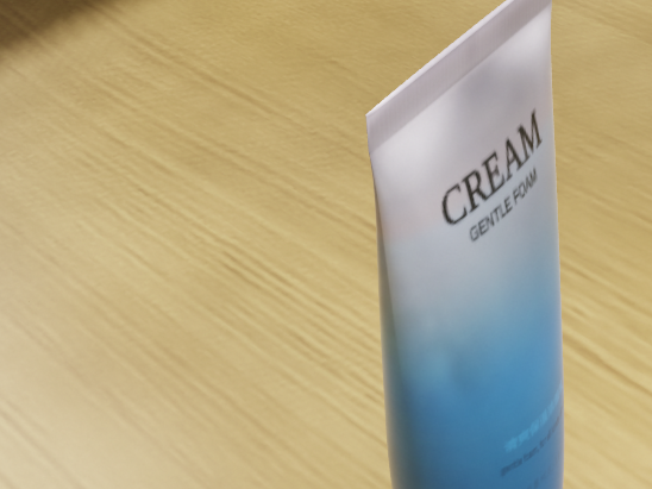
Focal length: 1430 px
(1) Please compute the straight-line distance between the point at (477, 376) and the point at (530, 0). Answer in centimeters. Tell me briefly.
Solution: approx 6.4 cm
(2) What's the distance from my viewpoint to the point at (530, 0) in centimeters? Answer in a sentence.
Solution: It's 23.8 cm away.
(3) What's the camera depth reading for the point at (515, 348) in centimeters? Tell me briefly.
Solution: Maybe 25.0 cm.
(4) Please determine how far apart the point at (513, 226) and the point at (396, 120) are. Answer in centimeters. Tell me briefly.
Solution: Close to 3.6 cm.
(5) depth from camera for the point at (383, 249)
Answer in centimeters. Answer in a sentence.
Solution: I'd say 22.6 cm.
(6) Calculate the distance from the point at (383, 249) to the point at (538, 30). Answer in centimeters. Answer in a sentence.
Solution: My estimate is 4.8 cm.
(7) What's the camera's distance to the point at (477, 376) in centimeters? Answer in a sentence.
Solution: It's 24.6 cm away.
